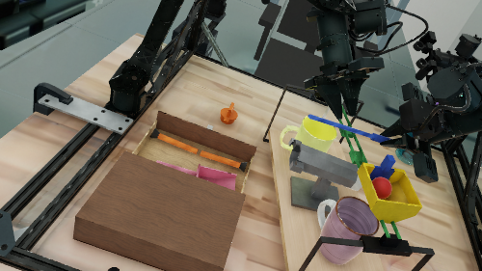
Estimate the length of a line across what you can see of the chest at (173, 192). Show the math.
Physical size ≈ 24.5 cm
Edge pixels: (109, 170), (239, 216)
Size in the image = √((239 - 109)² + (216 - 170)²) = 138 px
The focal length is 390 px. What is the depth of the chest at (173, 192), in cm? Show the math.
Distance = focal length × physical size / size in the image = 390 × 24.5 / 138 = 69.2 cm
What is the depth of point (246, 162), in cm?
86.5
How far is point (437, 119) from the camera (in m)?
0.677
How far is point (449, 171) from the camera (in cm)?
116.2
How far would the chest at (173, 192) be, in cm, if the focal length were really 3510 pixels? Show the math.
Distance = focal length × physical size / size in the image = 3510 × 24.5 / 138 = 623.2 cm
